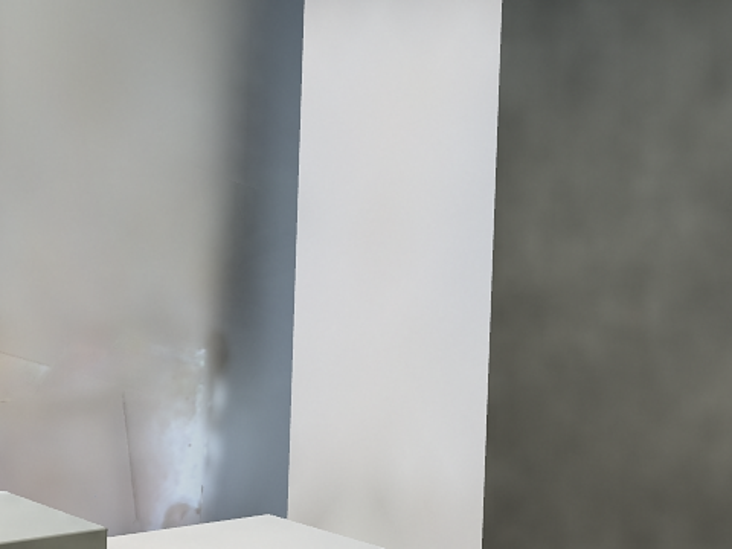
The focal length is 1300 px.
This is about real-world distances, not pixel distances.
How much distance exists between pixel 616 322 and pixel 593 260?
0.540 ft

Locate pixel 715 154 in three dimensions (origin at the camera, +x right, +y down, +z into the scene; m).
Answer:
(0.800, -0.274, 2.976)

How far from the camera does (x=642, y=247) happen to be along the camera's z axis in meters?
3.100

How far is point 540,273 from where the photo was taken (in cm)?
329.2

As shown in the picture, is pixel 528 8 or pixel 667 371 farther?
pixel 528 8

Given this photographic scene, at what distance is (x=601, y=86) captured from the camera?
3.176m

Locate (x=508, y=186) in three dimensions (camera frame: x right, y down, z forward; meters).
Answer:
(0.368, -0.227, 3.359)

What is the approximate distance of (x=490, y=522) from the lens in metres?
3.393

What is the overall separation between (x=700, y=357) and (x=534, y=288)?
0.484 m

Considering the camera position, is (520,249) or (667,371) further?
(520,249)

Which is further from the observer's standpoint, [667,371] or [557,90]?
[557,90]

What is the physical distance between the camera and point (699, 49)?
3.005m

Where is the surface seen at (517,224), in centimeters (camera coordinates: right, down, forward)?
(39.0, -12.7, 333.9)

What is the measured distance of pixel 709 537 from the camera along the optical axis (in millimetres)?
2982

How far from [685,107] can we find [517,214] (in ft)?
1.725

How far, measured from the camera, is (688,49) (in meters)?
3.022

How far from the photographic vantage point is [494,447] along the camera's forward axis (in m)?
3.384

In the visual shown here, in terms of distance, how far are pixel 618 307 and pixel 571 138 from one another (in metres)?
0.440

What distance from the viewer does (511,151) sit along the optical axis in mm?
3353

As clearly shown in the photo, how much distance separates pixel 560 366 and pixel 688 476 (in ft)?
1.389

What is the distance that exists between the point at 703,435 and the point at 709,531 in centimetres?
21.9
